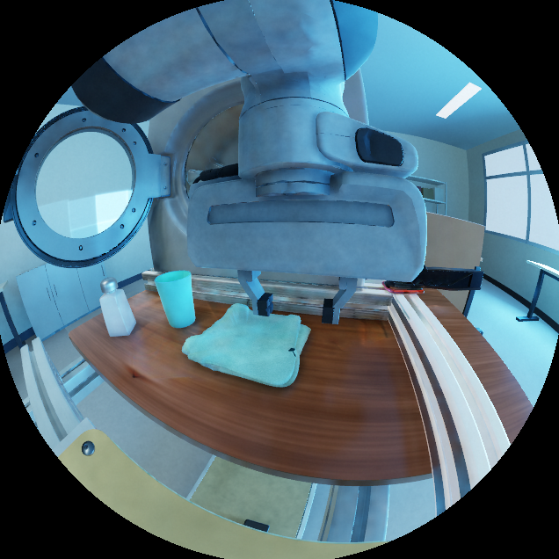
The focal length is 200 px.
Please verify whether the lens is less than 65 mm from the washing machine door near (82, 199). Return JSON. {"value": false}
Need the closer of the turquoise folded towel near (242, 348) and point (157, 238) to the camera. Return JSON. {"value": "turquoise folded towel near (242, 348)"}
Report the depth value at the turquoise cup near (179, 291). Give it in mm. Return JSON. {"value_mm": 212}
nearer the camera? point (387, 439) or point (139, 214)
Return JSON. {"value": "point (387, 439)"}
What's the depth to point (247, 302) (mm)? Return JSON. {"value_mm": 285}
